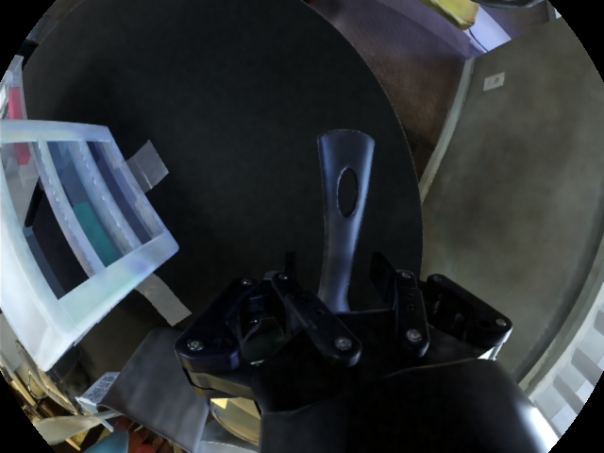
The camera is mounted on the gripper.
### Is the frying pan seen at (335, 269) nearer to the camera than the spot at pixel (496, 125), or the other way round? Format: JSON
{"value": "frying pan seen at (335, 269)"}

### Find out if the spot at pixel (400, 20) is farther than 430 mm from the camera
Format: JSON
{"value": true}

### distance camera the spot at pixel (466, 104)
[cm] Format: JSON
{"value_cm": 76.6}

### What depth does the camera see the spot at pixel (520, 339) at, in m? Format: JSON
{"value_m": 0.287}

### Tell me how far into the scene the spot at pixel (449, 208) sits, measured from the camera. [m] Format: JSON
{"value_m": 0.720}

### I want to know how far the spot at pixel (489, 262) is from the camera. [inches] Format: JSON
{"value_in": 18.4}

